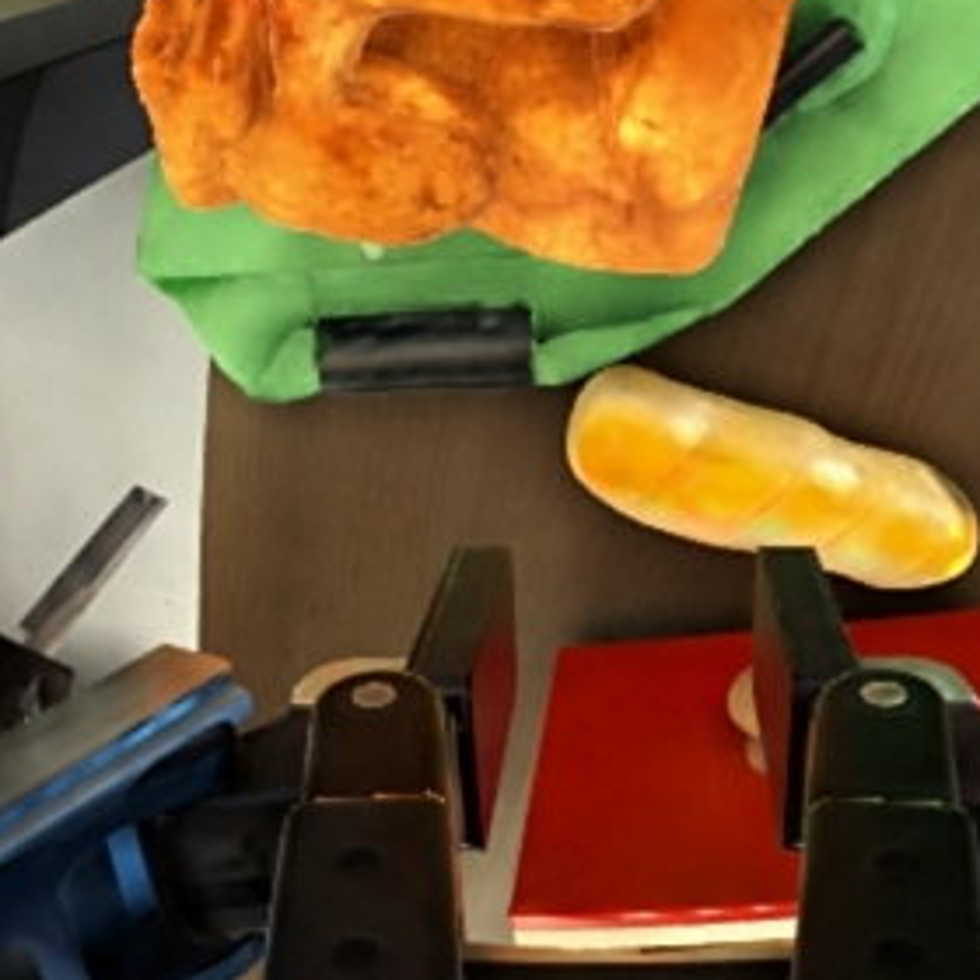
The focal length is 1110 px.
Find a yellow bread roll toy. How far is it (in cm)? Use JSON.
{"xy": [670, 474], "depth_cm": 24.3}
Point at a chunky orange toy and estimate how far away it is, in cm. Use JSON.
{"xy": [509, 64], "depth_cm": 17.9}
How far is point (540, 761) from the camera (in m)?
0.245
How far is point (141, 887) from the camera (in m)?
0.095
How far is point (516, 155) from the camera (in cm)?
18.3
